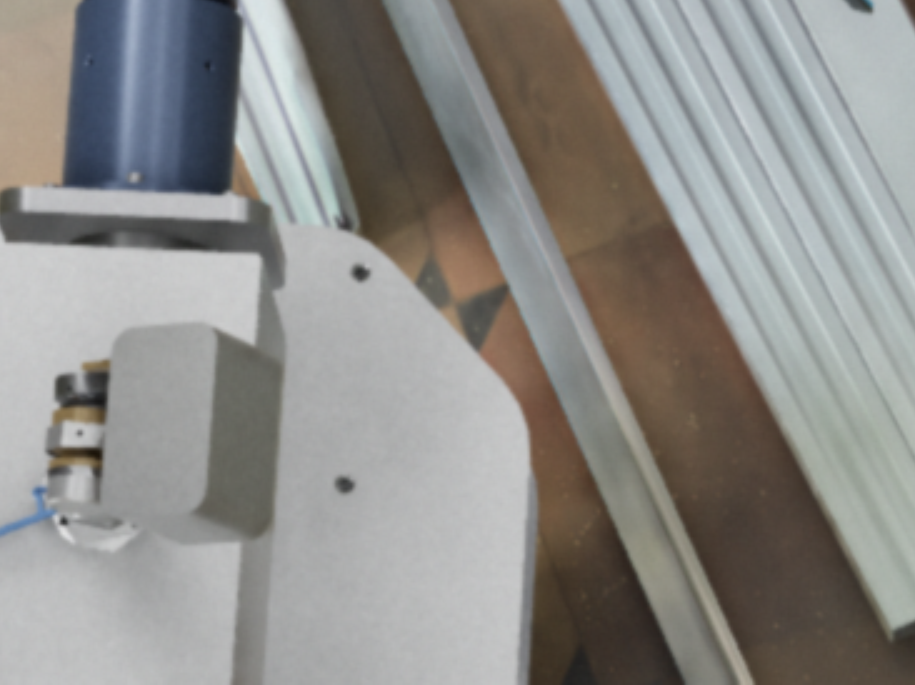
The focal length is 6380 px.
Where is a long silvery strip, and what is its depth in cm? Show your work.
Pixel: (581, 346)
Opposite edges: (484, 227), (539, 202)
Apparent size = sqrt((539 - 484)^2 + (227 - 202)^2) = 60 px
True size: about 4.2 cm
Depth = focal length * true size / apparent size = 6380 * 4.2 / 60 = 446.6 cm
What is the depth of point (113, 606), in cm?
365.8
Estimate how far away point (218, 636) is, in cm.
365.1
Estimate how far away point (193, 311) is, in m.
3.704
